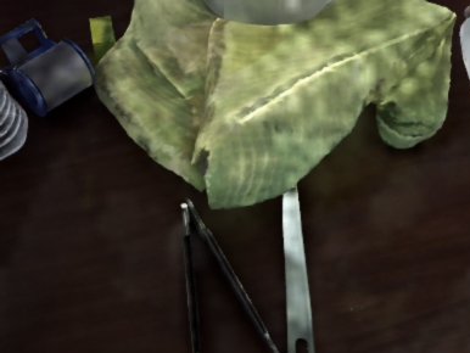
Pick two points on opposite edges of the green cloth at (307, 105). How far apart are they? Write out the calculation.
Actual size ≈ 29.5 cm
Endpoints: (104, 105), (447, 105)
Size in the image = 447 - 104 = 343 px
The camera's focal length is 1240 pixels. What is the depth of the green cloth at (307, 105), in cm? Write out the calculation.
Depth = focal length × actual size / size in the image = 1240 × 29.5 / 343 = 106.6 cm
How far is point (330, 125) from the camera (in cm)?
103.8
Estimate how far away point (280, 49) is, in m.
1.085
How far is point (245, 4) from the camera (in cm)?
111.7
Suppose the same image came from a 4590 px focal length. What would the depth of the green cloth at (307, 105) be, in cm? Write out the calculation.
Depth = focal length × actual size / size in the image = 4590 × 29.5 / 343 = 394.8 cm
